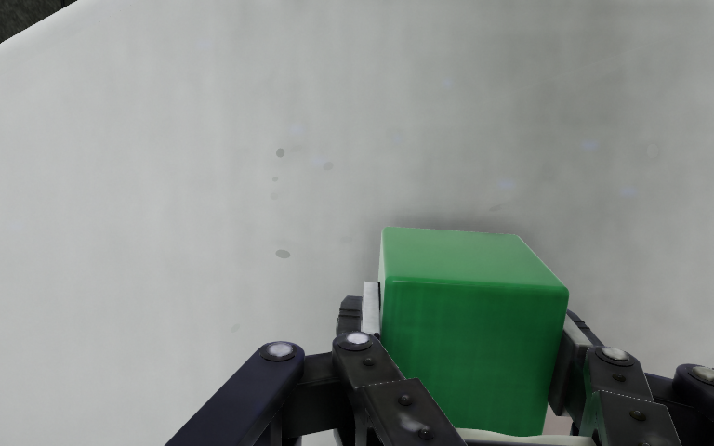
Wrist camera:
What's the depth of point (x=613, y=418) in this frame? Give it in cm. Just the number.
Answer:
8.8
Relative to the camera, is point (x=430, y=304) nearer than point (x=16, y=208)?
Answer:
Yes.
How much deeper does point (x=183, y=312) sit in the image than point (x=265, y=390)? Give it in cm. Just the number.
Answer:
10.7
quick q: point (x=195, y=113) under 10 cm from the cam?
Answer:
No.
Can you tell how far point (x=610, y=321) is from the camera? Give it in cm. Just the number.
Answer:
20.4
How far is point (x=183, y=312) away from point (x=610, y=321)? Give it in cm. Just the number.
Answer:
18.0
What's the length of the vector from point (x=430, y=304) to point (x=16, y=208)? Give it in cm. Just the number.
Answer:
17.1
